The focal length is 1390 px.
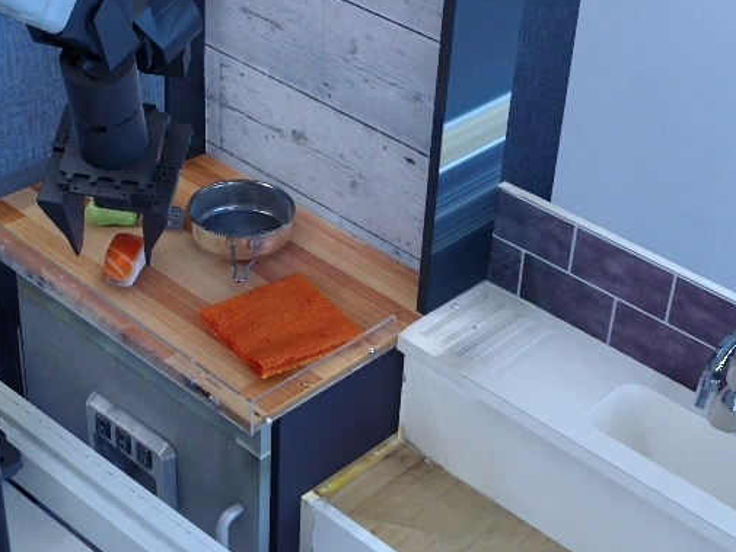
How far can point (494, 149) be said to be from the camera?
116.9cm

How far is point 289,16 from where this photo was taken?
124.6 cm

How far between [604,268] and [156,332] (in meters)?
0.376

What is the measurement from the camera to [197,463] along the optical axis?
1204 mm

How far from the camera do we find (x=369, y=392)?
1.194m

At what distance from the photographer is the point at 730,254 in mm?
1713

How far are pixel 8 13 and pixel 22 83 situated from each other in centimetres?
40.9

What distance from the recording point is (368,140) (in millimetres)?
1237

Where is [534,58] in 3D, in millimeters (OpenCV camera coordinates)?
(244, -318, 2044)

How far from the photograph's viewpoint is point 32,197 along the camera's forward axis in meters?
1.329

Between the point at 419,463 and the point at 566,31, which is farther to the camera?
the point at 566,31

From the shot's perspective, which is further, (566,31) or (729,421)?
(566,31)

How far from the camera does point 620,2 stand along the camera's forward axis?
1681 mm

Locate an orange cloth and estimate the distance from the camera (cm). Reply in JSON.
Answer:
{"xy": [276, 335], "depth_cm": 115.7}

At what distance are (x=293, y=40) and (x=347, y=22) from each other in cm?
7.7

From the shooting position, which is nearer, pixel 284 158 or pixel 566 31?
pixel 284 158

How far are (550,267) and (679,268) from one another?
128 millimetres

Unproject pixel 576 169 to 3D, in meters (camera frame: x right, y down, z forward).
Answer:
(0.274, -0.140, 1.833)

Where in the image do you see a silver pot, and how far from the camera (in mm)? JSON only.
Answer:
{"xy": [257, 225], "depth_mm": 1308}
